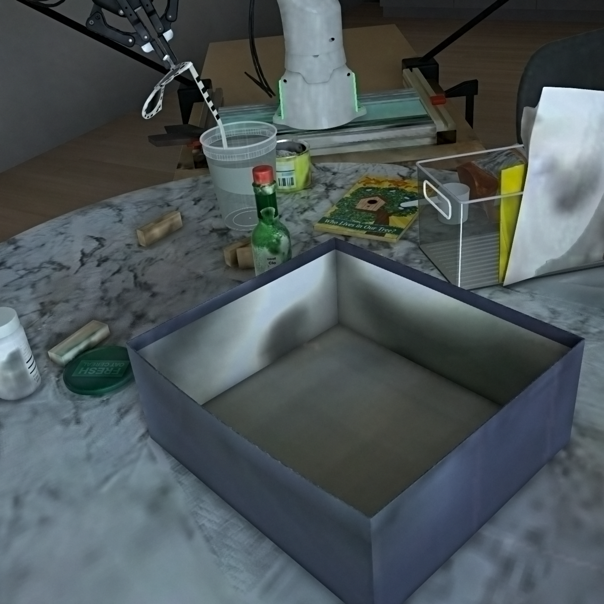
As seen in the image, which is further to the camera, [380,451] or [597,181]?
[597,181]

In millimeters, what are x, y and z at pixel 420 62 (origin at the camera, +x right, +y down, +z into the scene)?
(289, -585, 1805)

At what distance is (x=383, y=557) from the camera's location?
1.670ft

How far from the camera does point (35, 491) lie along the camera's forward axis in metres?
0.69

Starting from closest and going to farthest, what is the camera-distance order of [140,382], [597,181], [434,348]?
[140,382] → [434,348] → [597,181]

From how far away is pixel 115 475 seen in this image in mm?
700

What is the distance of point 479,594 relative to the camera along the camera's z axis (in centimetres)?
55.8

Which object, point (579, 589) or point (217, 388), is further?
point (217, 388)

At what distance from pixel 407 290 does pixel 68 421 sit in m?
0.38

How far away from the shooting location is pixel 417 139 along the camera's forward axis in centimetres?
142.2

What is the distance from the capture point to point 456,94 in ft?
4.94

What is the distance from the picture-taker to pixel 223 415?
0.75 m

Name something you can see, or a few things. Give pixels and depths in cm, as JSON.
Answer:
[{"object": "dark shoe box", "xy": [435, 405], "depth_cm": 74.1}, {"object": "green round lid", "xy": [79, 374], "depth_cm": 83.5}, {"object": "white paper pouch", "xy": [560, 128], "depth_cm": 82.1}, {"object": "yellow book", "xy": [361, 213], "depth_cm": 111.5}, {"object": "green bottle", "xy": [266, 252], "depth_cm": 88.3}]

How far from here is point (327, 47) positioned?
4.455 feet

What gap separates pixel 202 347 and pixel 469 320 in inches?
10.47

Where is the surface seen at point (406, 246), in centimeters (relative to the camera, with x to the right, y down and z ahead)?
(14.7, -7.8, 103.3)

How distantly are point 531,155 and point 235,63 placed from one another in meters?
1.44

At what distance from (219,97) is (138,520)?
1.24 metres
